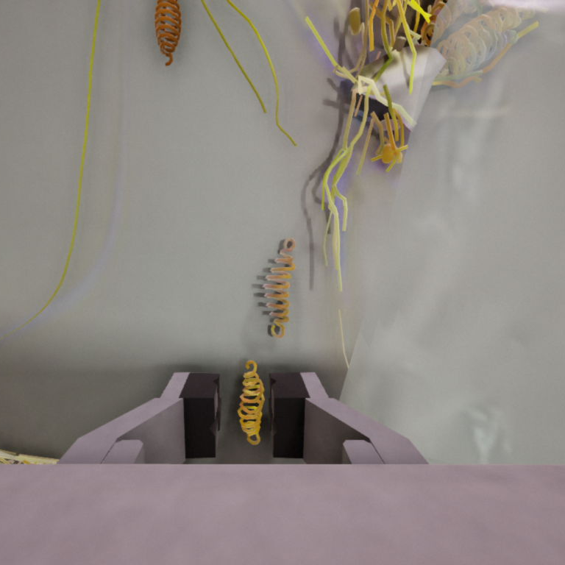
1. how far till the fingertips are even with the spot at 351,354
0.6 cm
2. Check whether the end effector's approach axis comes within 5 cm of the spot at 351,354.
yes
3. In which direction and by how much should the end effector translate sideways to align with the spot at 30,65?
left by 6.6 cm
4. How much lateral travel brings the tool tip in line with the spot at 176,295?
left by 2.3 cm
5. In the wrist cam, what up/down offset separates the end effector's pointing axis from the spot at 176,295?
up by 3.1 cm
